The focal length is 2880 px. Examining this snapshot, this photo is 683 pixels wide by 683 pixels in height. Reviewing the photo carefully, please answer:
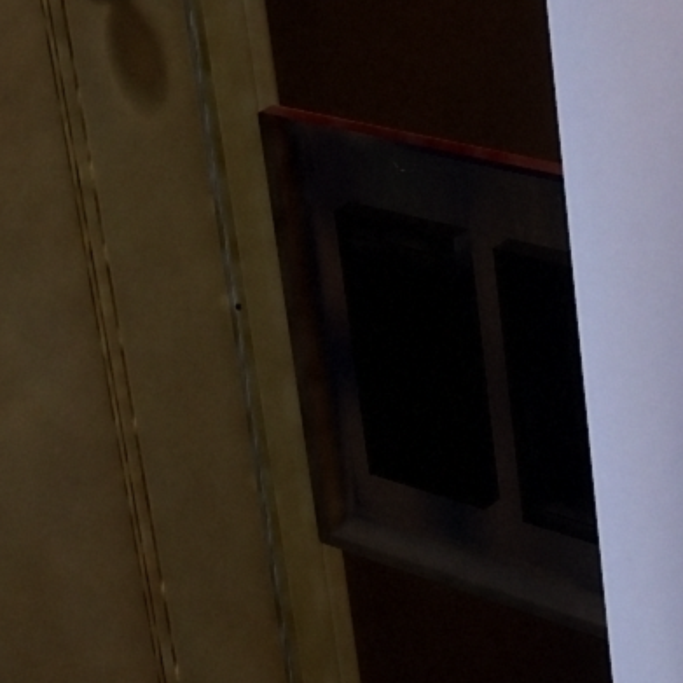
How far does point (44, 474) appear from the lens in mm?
1982

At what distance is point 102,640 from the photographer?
2.062 m

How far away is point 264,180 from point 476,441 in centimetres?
140.2

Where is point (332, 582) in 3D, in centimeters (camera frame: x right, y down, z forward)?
(-0.7, 18.4, 220.5)

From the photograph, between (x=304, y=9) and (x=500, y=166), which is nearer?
(x=500, y=166)

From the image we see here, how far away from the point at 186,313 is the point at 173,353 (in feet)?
0.098

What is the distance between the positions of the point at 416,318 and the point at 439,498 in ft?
0.172

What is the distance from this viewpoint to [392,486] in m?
0.694

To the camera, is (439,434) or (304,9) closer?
(439,434)

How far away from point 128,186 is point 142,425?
0.177m

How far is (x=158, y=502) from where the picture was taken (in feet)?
6.766

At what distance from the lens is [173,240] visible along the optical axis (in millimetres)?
2016

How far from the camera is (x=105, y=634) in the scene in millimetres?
2063

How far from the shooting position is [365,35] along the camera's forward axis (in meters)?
2.122

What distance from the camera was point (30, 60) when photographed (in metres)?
1.889

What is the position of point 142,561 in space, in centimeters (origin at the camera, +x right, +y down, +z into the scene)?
(-14.3, 15.8, 207.2)

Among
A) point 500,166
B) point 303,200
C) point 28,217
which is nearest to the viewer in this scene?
point 500,166

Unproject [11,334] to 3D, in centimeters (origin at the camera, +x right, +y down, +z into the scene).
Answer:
(-22.1, -0.5, 192.9)

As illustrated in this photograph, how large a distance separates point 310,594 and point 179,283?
300 mm

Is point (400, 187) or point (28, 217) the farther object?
point (28, 217)

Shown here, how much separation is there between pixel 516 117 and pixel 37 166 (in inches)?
19.84

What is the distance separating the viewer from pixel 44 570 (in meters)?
2.002

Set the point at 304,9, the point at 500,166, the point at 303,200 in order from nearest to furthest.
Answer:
the point at 500,166
the point at 303,200
the point at 304,9
